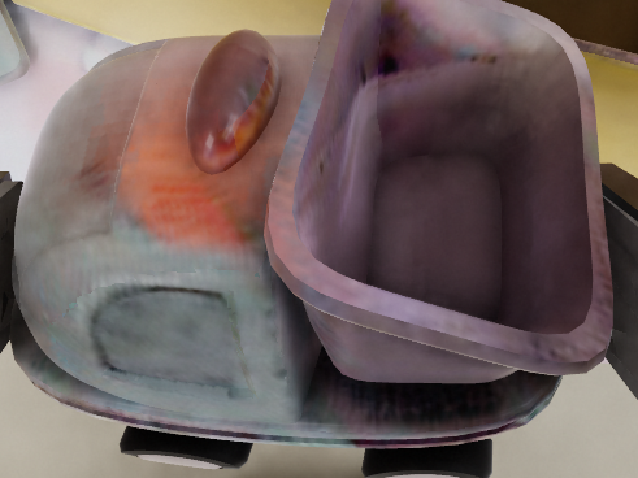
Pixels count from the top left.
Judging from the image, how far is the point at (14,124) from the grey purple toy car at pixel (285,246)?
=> 0.210 metres
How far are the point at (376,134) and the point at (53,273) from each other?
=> 0.037 metres
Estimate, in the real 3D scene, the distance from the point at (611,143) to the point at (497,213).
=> 0.104 metres
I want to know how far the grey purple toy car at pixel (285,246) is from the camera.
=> 0.037 metres
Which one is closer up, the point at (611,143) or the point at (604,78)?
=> the point at (604,78)
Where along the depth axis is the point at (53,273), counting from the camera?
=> 0.048 metres
